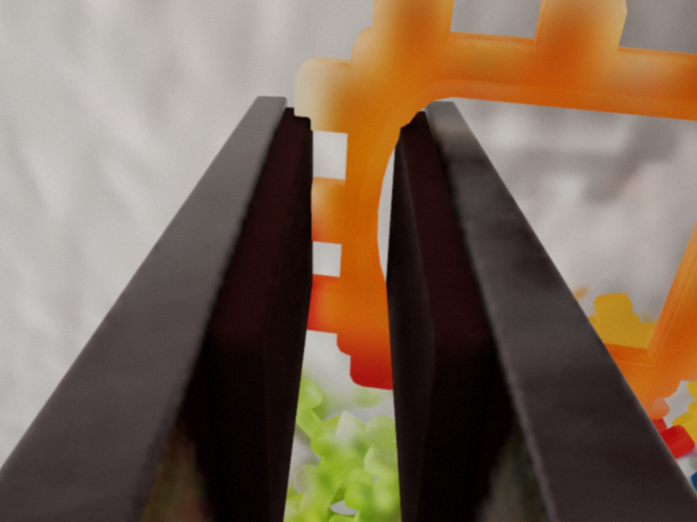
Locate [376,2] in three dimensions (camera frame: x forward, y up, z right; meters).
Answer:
(0.058, 0.024, 0.003)

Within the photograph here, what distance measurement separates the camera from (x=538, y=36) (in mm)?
58

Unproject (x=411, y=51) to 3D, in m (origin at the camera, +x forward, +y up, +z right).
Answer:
(0.060, 0.020, 0.006)

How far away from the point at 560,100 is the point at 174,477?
0.161ft

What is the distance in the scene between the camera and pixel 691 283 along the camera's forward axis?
7.0cm

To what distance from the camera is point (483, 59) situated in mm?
59

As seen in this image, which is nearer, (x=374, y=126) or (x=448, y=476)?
(x=448, y=476)

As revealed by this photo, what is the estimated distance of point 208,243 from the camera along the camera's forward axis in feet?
0.14

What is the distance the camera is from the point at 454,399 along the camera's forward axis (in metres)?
0.04

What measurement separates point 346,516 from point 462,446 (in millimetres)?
147

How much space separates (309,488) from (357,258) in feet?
0.36

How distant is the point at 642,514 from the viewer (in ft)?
0.08

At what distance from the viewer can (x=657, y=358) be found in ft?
0.25

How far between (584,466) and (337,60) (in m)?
0.05

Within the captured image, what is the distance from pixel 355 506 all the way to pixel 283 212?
0.448ft

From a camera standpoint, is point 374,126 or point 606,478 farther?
point 374,126

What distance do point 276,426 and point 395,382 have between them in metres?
0.02

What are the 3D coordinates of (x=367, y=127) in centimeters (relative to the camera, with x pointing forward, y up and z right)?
(6.6, 1.4, 0.2)

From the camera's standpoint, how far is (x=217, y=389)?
36 millimetres

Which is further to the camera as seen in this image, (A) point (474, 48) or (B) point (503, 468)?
(A) point (474, 48)

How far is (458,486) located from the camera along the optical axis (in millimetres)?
40
